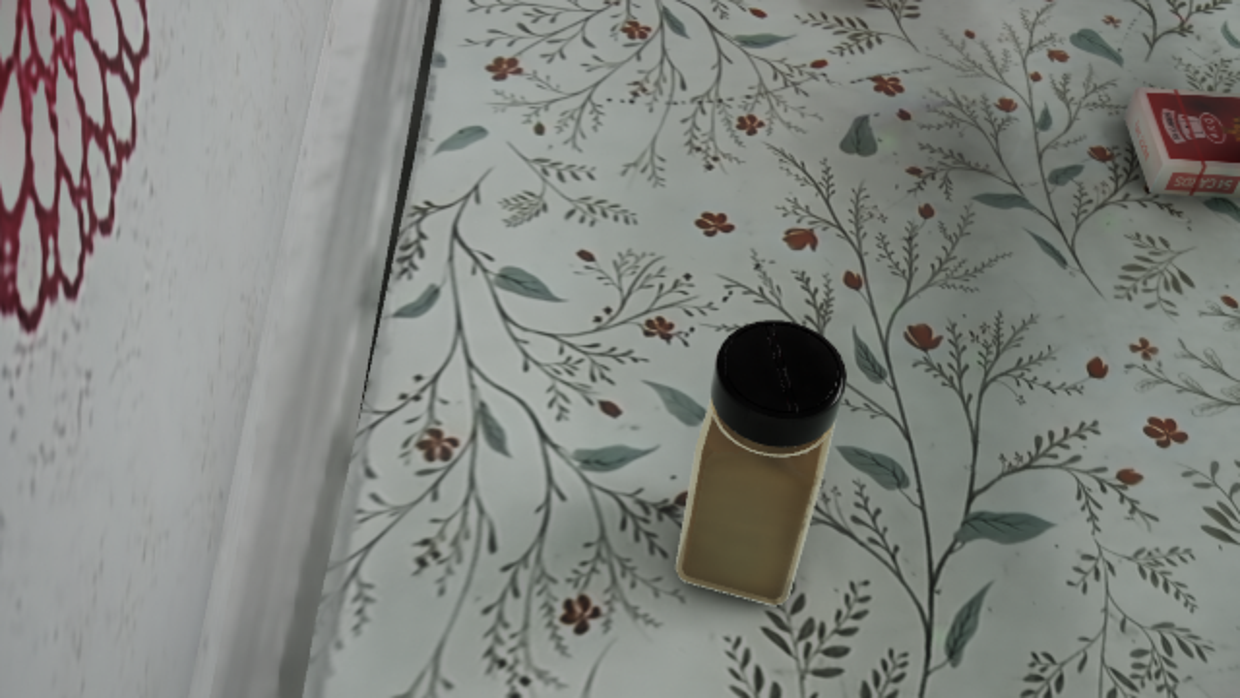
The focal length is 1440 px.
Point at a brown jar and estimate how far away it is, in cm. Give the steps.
Location: (723, 530)
Endpoints: (687, 487), (811, 516)
Apparent span = sqrt((811 - 687)**2 + (516 - 487)**2) = 127 px
Real span ~ 4.2 cm
Distance from the camera = focal length * real span / apparent span = 1440 * 4.2 / 127 = 47.6 cm
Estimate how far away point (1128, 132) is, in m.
0.719
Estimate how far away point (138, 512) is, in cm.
43.2
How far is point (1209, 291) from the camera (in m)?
0.648
